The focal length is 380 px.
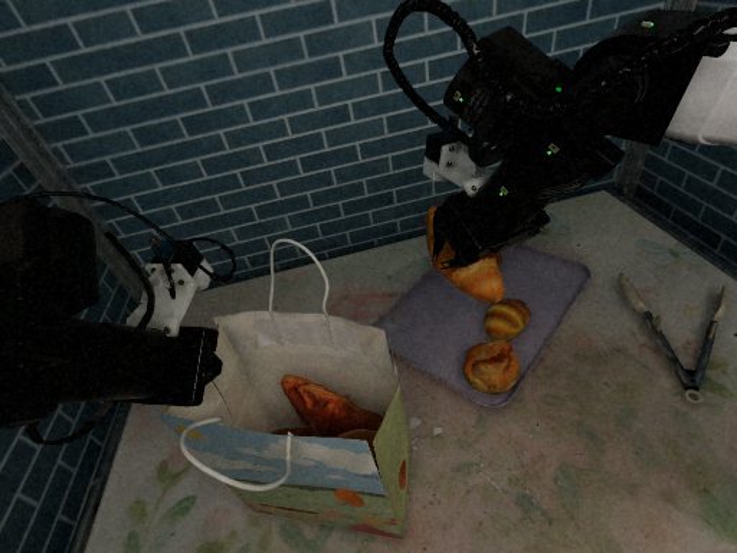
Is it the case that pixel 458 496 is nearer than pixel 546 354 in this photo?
Yes

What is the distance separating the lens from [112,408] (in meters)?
0.724

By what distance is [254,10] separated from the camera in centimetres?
61.0

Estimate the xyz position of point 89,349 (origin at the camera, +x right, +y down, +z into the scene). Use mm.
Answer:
(-181, 47, 248)

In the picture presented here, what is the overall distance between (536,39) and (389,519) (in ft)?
2.700

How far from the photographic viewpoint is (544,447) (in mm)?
521

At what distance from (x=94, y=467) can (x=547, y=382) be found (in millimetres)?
758

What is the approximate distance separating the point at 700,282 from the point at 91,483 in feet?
3.616

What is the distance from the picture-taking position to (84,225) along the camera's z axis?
0.278 m

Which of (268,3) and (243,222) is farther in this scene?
(243,222)

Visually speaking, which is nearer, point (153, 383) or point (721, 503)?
point (153, 383)

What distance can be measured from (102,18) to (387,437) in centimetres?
72.6

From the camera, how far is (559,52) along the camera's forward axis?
2.421ft

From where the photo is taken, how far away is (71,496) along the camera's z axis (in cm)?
58.7

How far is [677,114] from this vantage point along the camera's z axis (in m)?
0.225

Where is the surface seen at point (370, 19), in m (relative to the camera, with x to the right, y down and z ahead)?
(0.004, -0.434, 0.646)

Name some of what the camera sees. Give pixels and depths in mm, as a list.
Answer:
- paper bag (353, 372): 451 mm

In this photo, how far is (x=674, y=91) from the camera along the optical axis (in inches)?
8.59
